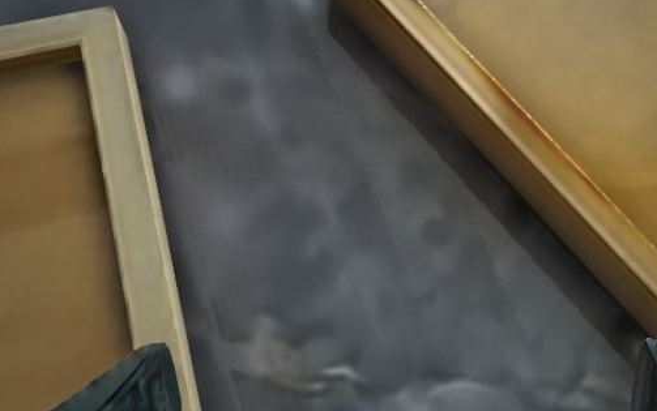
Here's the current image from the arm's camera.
Prompt: Camera-to-point at <50, 322> range in centimeters?
Response: 18.4 centimetres

Prompt: i need the depth for the point at <571, 93>
(in centimeters)
Response: 20.7 centimetres

Prompt: So how far away from us is the point at <263, 368> in this picture in centimeters?
Response: 19.2 centimetres

Prompt: Could you work out the distance between the point at <571, 93> and the point at <264, 256> in centimeters?
Response: 10.1 centimetres

Prompt: What's the camera depth reading for the point at <397, 345> in centimeters?
Response: 19.3 centimetres

